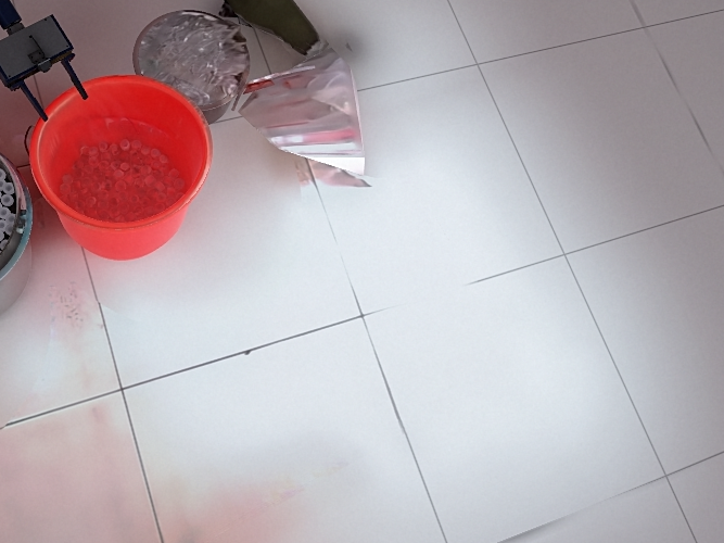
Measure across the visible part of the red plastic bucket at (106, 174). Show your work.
Real span ≈ 38.8 cm
Edges: (54, 208), (200, 110)
Span in the image = √((200 - 54)² + (208 - 110)²) = 176 px
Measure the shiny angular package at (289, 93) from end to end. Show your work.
Real span ≈ 30.5 cm
Edges: (249, 81), (360, 115)
Span in the image = √((360 - 249)² + (115 - 81)²) = 116 px
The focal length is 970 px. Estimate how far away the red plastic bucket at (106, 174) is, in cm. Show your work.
Distance = focal length × real span / span in the image = 970 × 38.8 / 176 = 213.8 cm
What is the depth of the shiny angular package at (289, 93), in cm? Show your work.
Distance = focal length × real span / span in the image = 970 × 30.5 / 116 = 255.0 cm
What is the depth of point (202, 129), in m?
2.175
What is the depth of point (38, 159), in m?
2.058
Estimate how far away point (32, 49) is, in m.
1.984
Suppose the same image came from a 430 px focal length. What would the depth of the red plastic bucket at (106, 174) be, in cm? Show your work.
Distance = focal length × real span / span in the image = 430 × 38.8 / 176 = 94.8 cm
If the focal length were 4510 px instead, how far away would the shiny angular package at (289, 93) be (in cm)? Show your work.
Distance = focal length × real span / span in the image = 4510 × 30.5 / 116 = 1185.8 cm
